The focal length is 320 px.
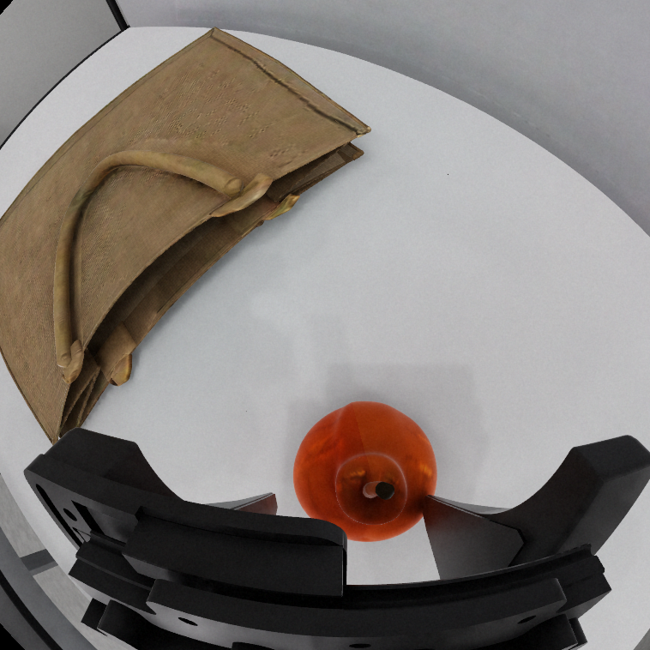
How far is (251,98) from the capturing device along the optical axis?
225mm

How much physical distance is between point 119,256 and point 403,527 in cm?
24.1

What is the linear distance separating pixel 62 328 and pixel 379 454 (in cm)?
22.1

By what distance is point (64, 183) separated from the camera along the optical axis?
232 millimetres

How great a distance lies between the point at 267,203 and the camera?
0.237 metres

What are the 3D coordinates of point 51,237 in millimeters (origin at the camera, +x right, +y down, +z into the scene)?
(-261, -80, 220)

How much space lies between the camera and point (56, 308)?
0.180m

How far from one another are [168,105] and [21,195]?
21.5 cm

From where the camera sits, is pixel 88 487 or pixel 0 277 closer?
pixel 88 487

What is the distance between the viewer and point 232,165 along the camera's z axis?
20.5 centimetres

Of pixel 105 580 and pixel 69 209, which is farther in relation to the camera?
pixel 69 209

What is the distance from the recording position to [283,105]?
223 millimetres

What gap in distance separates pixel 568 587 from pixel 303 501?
14.4cm

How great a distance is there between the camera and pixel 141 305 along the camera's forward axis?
0.751 ft

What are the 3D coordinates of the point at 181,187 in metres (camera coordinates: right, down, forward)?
(-0.106, -0.098, 0.203)

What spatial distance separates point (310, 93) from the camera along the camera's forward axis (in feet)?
0.741

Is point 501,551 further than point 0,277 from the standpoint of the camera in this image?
No
